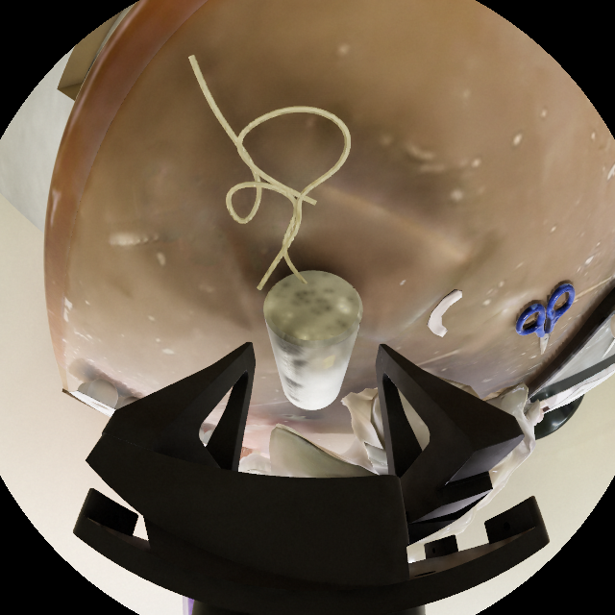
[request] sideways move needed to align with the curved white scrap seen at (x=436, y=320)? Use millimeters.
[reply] Close to 63mm right.
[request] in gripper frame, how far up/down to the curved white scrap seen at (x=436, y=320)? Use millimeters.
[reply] Move 16mm up.
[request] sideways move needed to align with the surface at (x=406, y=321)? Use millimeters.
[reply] Close to 47mm right.
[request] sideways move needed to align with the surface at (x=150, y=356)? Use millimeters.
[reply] Close to 133mm left.
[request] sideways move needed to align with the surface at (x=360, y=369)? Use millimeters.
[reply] Close to 32mm right.
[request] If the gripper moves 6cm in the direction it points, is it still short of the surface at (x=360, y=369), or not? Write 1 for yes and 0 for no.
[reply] 0
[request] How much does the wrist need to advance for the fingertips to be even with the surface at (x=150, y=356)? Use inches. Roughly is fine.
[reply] It's 1in.
